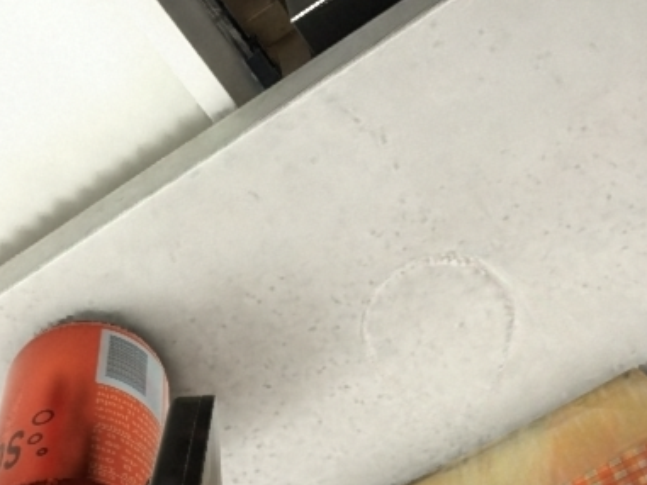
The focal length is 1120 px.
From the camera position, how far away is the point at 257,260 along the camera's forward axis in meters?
0.442

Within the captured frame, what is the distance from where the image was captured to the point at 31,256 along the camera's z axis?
0.448 meters

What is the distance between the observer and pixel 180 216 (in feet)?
1.409

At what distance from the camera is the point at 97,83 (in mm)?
567

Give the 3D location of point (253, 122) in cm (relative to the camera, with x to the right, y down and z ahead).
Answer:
(-2.6, -4.5, 41.8)

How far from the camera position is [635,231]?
454 mm

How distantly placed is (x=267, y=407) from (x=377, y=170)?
0.384 feet

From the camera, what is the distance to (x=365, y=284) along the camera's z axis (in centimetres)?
45.2

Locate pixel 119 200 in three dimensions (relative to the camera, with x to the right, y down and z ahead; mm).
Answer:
(-81, -16, 438)

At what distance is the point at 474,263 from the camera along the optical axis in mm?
453

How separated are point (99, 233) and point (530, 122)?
0.560 feet

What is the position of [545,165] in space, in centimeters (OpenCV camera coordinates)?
(8.6, -3.0, 43.6)

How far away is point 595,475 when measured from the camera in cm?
42.8

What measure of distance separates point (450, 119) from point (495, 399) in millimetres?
133

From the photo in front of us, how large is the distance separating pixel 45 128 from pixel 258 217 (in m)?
0.192

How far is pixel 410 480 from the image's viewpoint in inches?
19.75
